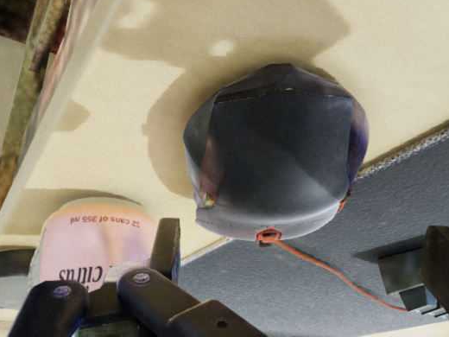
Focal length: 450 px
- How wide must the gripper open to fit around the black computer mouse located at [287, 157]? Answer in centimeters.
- 6.2 cm
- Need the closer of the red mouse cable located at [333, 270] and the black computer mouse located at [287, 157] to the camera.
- the black computer mouse
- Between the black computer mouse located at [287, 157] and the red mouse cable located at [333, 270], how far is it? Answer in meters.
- 0.216 m
